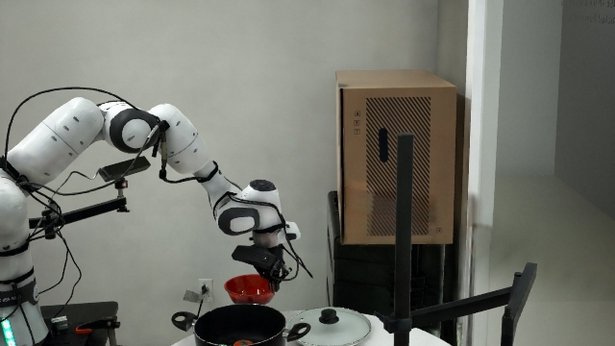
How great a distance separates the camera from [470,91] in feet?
6.558

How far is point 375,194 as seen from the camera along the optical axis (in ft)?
6.695

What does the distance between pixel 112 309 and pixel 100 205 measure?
287 mm

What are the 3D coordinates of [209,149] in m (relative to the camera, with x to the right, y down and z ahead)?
(-0.401, -0.097, 2.781)

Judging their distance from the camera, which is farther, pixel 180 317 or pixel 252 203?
pixel 180 317

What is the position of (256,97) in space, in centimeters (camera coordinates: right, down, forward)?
(-20.7, -30.4, 272.4)

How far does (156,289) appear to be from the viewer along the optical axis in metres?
2.941

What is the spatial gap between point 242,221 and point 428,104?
2.124ft

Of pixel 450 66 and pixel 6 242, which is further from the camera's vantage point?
pixel 450 66

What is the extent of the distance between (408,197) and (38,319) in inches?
37.39

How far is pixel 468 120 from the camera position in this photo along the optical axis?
2032 millimetres

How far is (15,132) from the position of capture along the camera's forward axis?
2.783m

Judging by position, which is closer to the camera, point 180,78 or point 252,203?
point 252,203

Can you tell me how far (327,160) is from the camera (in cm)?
278.1

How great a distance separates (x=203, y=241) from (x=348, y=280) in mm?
895

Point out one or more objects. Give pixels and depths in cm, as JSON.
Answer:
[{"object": "black pot", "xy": [209, 330], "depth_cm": 187.5}]

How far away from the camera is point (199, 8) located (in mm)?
2643

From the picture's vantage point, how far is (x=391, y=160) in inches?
79.33
